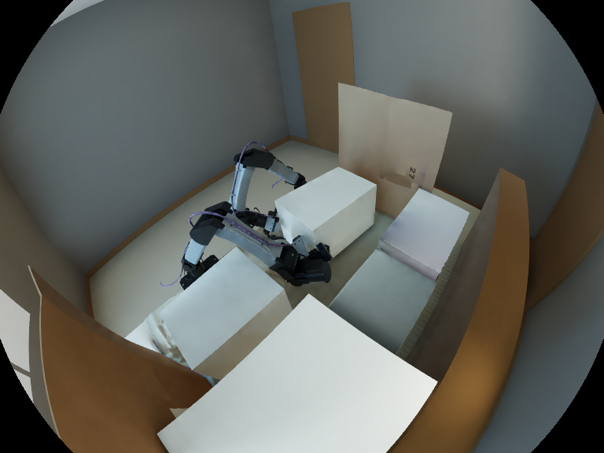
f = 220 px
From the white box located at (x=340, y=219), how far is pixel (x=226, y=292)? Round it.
about 45 centimetres
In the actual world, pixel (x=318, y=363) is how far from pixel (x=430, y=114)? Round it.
about 80 centimetres
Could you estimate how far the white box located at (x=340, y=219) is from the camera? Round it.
about 77 centimetres
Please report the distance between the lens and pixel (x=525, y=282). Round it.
about 27 centimetres
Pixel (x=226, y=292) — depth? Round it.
about 58 centimetres
